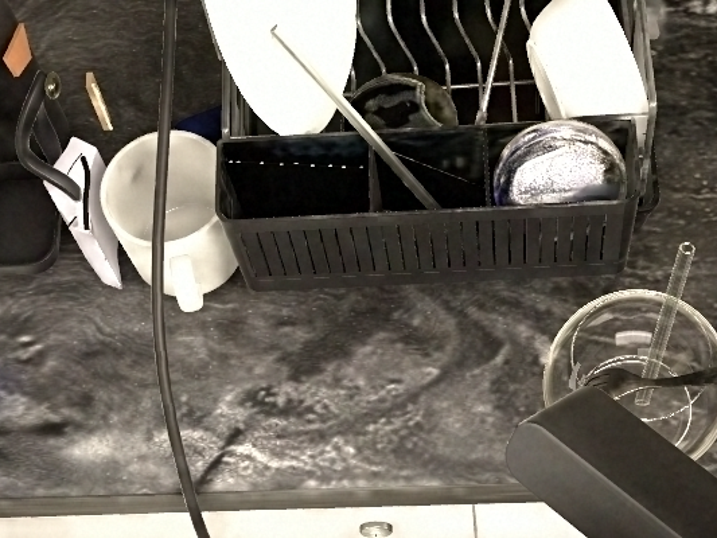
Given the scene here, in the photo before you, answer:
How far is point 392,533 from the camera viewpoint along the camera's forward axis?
1.280 metres

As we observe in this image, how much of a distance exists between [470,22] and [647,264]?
0.235 metres

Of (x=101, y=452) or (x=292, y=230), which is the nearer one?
(x=292, y=230)

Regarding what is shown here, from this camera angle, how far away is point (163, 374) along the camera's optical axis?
3.782 ft

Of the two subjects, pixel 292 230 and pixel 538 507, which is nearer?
pixel 292 230

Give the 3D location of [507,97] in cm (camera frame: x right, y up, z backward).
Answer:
(11.0, 12.7, -128.1)

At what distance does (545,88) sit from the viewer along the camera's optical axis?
1.164m

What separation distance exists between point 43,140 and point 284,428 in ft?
0.847

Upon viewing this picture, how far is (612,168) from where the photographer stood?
1102 millimetres

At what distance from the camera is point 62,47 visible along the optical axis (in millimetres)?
1353

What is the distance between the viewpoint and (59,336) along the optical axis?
1243mm

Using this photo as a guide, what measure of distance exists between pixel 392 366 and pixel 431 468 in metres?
0.080

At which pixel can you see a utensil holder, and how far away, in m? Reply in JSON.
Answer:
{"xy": [330, 207], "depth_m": 1.163}

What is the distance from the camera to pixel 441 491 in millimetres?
1176

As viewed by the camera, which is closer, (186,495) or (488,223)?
(488,223)

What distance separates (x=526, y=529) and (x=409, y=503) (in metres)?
0.119

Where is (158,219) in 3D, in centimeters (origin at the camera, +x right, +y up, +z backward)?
(-13.3, 3.3, -115.1)

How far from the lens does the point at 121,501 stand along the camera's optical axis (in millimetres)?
1193
